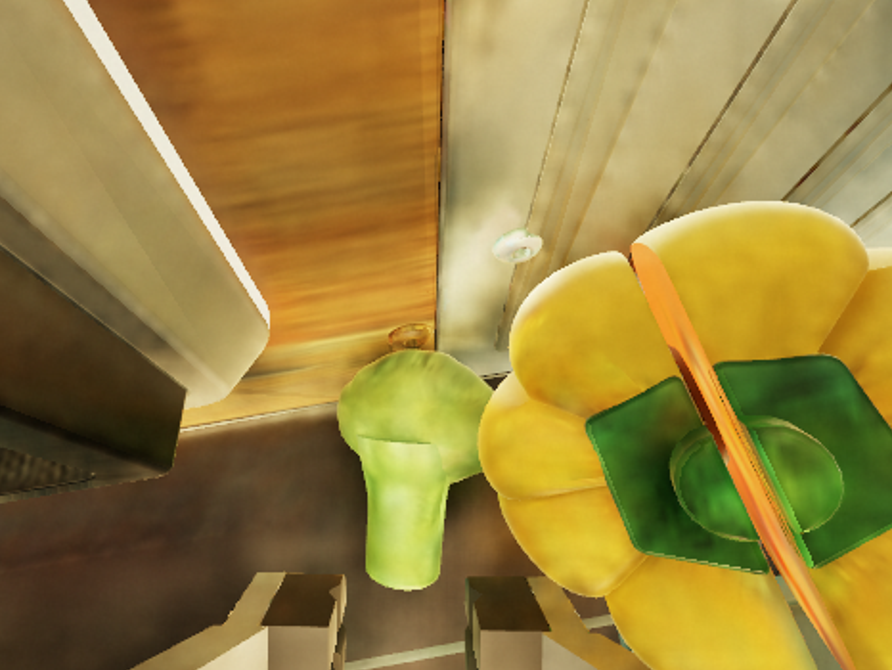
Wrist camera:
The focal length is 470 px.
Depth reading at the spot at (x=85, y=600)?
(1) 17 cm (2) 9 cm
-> 2
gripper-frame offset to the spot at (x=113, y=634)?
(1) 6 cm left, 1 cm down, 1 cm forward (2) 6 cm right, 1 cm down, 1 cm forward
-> 1
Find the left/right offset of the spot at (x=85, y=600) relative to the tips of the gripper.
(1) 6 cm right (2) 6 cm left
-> 2
